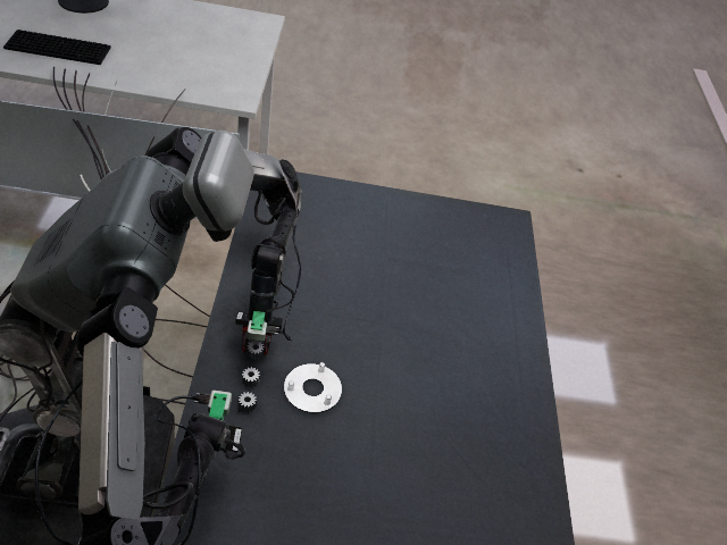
[INFO] sensor-to-pixel (73, 274) distance: 1.34 m.
[INFO] the silver carrier plate at pixel (322, 405) distance from lens: 1.75 m.
[INFO] depth at pixel (82, 258): 1.33 m.
[INFO] deeper of pixel (411, 497) and the keyboard at pixel (52, 47): The keyboard at pixel (52, 47).
[INFO] pixel (262, 303) z distance from camera: 1.75 m.
[INFO] farther of pixel (440, 266) and pixel (291, 224): Pixel (440, 266).
[INFO] measured depth of pixel (573, 510): 2.67 m.
